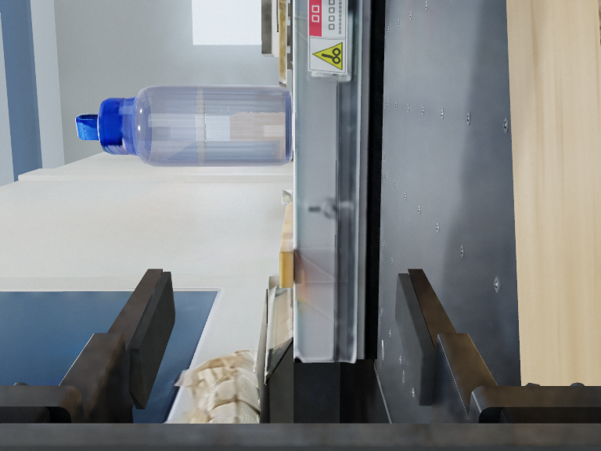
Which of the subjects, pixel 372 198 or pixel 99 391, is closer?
pixel 99 391

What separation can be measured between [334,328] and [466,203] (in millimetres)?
468

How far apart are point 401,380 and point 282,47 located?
0.41 meters

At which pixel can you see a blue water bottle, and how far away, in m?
(169, 121), 0.813 m

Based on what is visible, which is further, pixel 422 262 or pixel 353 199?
pixel 353 199

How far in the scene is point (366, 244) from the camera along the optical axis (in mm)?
854

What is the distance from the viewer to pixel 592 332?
22.6 centimetres

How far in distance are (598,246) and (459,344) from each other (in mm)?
100

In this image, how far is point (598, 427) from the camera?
0.10 metres

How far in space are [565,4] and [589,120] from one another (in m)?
0.05

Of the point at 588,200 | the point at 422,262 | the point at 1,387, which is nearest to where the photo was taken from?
the point at 1,387

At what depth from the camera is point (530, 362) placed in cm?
28.5

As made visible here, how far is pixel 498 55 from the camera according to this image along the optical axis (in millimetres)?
357

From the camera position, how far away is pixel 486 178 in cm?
38.0

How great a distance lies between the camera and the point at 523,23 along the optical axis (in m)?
0.29

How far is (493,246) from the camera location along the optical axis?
0.37 meters

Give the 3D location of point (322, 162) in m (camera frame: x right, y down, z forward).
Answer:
(0.026, -0.075, 0.823)

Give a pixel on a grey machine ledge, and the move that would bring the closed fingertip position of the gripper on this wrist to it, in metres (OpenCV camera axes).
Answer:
(336,95), offset (0.047, -0.172, 0.617)

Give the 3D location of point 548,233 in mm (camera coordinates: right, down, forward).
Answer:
(95, 3, 264)
